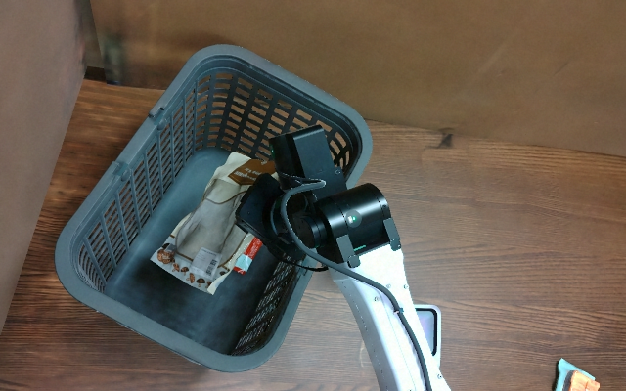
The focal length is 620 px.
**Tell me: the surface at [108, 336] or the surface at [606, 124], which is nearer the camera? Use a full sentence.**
Comparing how far the surface at [108, 336] and the surface at [606, 124] are from the camera, the nearer is the surface at [108, 336].

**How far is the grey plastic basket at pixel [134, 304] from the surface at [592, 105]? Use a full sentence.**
From the grey plastic basket at pixel [134, 304] to the surface at [592, 105] it is 0.945 metres.

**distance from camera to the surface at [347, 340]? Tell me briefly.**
The surface at [347, 340] is at a depth of 1.080 metres.

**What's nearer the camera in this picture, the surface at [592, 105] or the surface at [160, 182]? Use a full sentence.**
In this photo, of the surface at [592, 105] and the surface at [160, 182], the one closer to the camera is the surface at [160, 182].

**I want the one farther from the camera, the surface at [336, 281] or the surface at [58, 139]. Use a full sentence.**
Comparing the surface at [336, 281] with the surface at [58, 139], the object at greater depth is the surface at [58, 139].

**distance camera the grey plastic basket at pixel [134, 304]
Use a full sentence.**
The estimated depth of the grey plastic basket at pixel [134, 304] from the camera is 0.984 metres.

